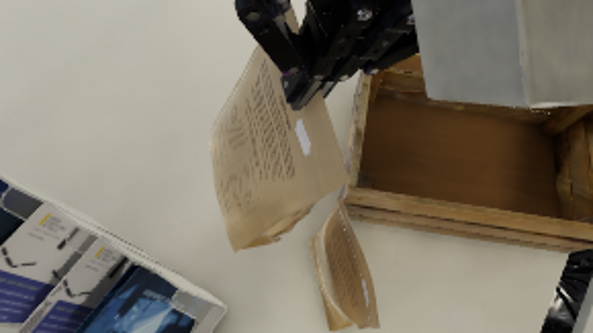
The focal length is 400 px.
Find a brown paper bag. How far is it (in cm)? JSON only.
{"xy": [272, 146], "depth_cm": 27.2}
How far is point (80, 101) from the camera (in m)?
0.60
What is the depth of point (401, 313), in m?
0.54
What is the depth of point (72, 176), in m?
0.56
